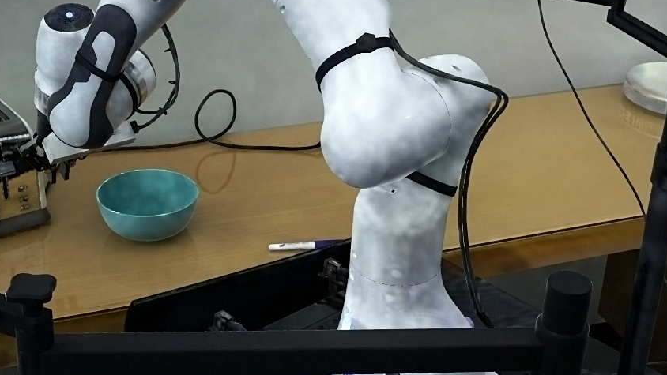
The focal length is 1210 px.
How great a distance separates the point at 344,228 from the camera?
2124mm

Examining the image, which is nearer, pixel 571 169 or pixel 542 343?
pixel 542 343

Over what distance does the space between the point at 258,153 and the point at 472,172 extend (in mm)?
420

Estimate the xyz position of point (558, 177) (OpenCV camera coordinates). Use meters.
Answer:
(0.436, -0.020, 2.336)

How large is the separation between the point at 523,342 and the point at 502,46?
1.758 metres

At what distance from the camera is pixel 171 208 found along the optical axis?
2.134m

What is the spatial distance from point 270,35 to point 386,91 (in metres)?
1.143

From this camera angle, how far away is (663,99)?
258.2 centimetres

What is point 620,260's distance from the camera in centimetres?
296.2

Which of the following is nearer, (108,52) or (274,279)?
(108,52)

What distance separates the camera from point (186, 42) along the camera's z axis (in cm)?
235.1

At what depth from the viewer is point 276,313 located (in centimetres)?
181.2

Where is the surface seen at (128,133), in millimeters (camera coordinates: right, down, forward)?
(-312, -83, 1850)

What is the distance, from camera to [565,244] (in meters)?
2.175

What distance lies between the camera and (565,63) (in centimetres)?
272.2

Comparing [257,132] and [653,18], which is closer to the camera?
[257,132]

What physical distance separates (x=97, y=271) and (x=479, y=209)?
697mm
